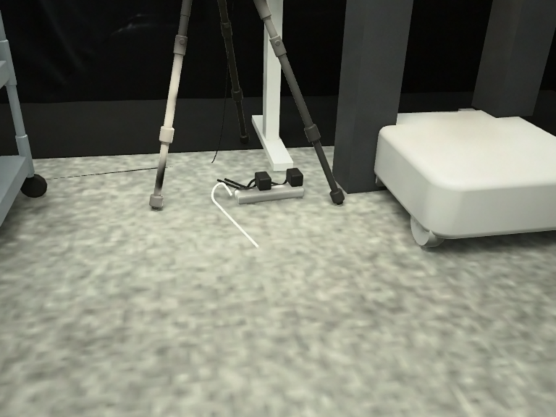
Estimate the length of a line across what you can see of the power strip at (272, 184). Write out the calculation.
Real size ≈ 21.7 cm
Edges: (234, 189), (303, 181)
Size in pixels = √((303 - 234)² + (189 - 181)²) = 69 px
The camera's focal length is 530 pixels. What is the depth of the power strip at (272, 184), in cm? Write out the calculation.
Distance = focal length × real size / size in pixels = 530 × 21.7 / 69 = 166.7 cm
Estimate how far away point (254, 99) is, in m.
2.60
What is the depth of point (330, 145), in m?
2.09
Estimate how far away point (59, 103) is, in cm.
245.6
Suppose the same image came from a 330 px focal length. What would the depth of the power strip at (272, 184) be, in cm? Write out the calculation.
Distance = focal length × real size / size in pixels = 330 × 21.7 / 69 = 103.8 cm
